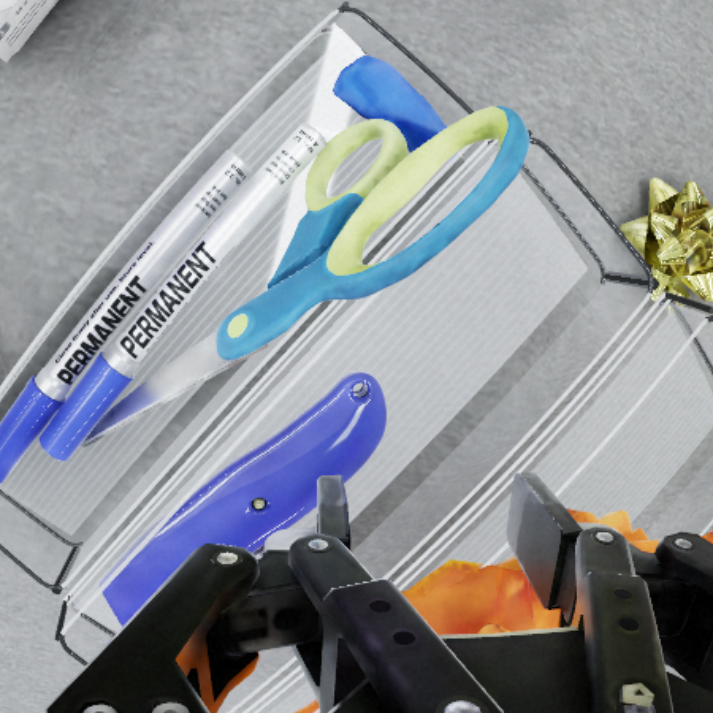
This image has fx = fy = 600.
distance camera to the gold bow at (x=702, y=265):
11 inches.
distance camera to the marker at (x=160, y=309):
9 inches.
distance camera to pixel (x=165, y=373):
9 inches.
